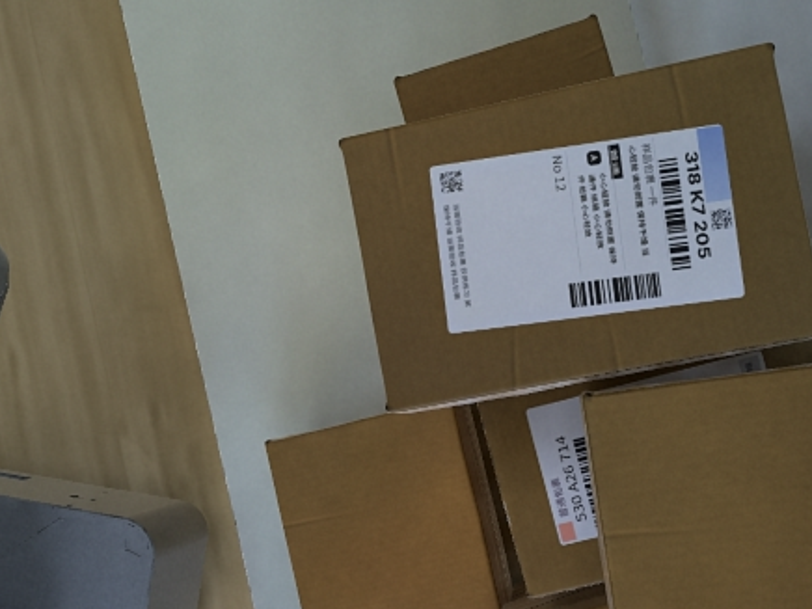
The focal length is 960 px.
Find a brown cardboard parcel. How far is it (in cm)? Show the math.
Position in the image: (527, 200)
Edges: (365, 278), (800, 188)
Apparent size = √((800 - 365)² + (278 - 188)²) = 444 px
Real size ≈ 19.4 cm
Distance = focal length × real size / apparent size = 960 × 19.4 / 444 = 41.9 cm
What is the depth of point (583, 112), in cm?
42.5
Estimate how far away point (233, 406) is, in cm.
75.3
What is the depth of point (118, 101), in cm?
156.0
